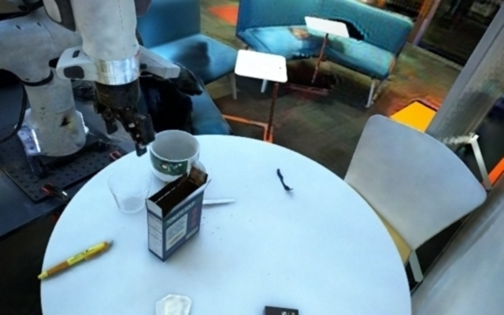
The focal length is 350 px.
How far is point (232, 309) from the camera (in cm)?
65.7
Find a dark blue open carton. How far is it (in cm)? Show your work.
Location: (184, 200)
Edge pixels: (148, 236), (211, 179)
Apparent size = sqrt((211 - 148)**2 + (236 - 179)**2) = 85 px
Real size ~ 16.5 cm
Distance = focal length * real size / apparent size = 350 * 16.5 / 85 = 67.9 cm
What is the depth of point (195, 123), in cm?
211.5
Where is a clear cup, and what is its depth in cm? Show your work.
Location: (131, 184)
Edge pixels: (121, 167), (144, 206)
Apparent size = sqrt((144 - 121)**2 + (206 - 167)**2) = 45 px
Real size ~ 10.0 cm
Distance = focal length * real size / apparent size = 350 * 10.0 / 45 = 77.8 cm
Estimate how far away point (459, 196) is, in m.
1.132
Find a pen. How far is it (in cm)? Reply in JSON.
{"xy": [96, 248], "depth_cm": 68.9}
